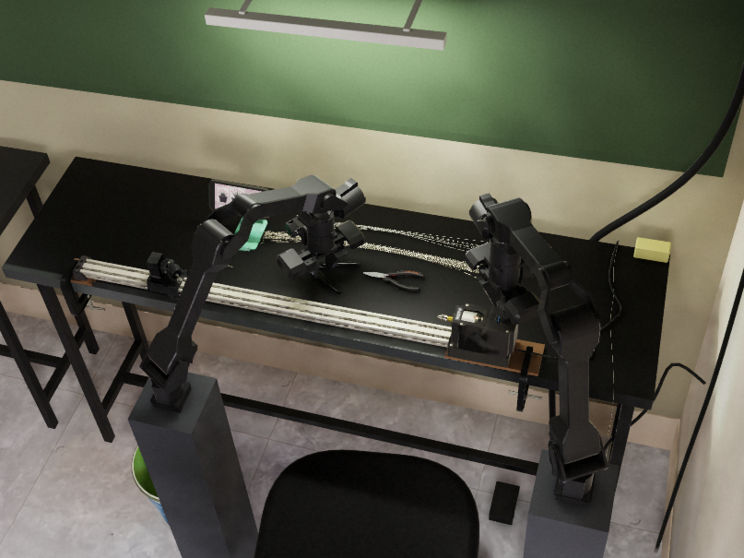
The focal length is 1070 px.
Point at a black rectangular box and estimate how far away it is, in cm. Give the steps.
Location: (502, 515)
Edges: (499, 522), (508, 483)
Size in the image = √((508 − 499)² + (522 − 483)²) = 40 px
Physical size ≈ 10.6 cm
Distance from the camera = focal length × physical size / size in the image = 1070 × 10.6 / 40 = 283.6 cm
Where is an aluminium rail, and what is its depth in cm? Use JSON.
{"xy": [394, 323], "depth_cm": 219.4}
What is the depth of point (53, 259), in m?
2.476
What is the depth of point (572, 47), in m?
2.031
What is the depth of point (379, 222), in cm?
243.3
